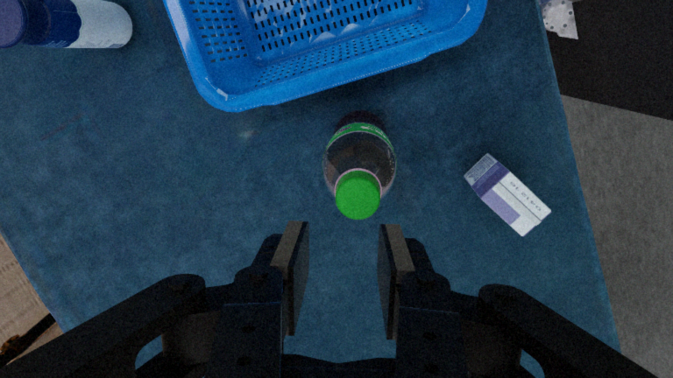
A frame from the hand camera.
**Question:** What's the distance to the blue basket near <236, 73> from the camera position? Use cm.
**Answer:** 45.3 cm.

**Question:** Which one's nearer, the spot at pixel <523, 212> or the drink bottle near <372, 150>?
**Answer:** The drink bottle near <372, 150>.

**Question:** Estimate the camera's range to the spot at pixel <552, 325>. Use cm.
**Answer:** 9.6 cm.

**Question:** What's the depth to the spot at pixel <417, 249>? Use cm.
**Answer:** 14.2 cm.

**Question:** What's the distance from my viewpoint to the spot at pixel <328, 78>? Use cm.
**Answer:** 40.1 cm.

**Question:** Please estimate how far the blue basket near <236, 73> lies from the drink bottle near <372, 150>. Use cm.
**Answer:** 19.5 cm.

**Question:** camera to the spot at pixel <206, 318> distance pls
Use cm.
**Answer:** 10.7 cm.

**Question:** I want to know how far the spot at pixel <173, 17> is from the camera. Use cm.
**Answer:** 39.3 cm.

